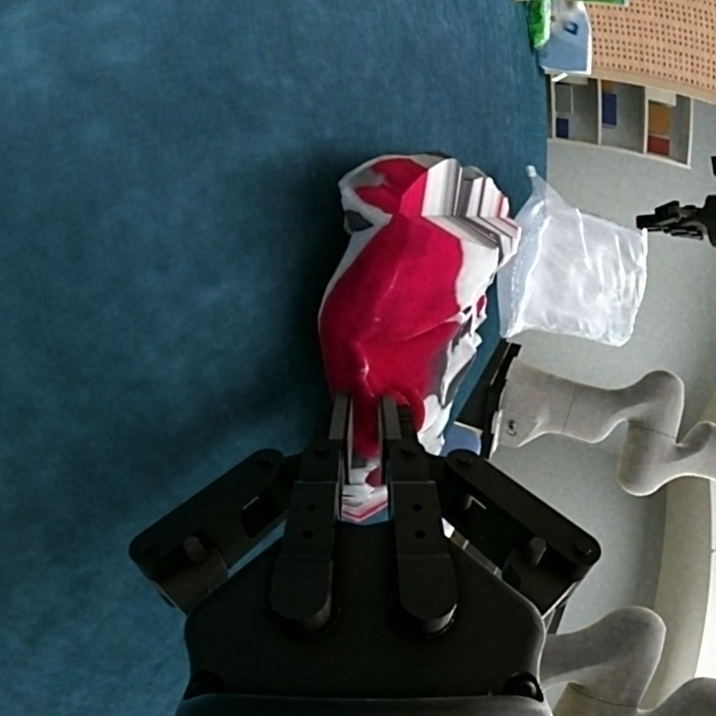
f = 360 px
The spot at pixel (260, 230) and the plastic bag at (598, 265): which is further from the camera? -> plastic bag at (598, 265)
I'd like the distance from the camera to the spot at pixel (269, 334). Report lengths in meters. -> 0.157
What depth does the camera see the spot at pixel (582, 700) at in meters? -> 0.228
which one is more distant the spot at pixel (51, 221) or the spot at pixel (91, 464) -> spot at pixel (91, 464)
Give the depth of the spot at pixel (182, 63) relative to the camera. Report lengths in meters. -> 0.084
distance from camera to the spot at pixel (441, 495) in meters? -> 0.112
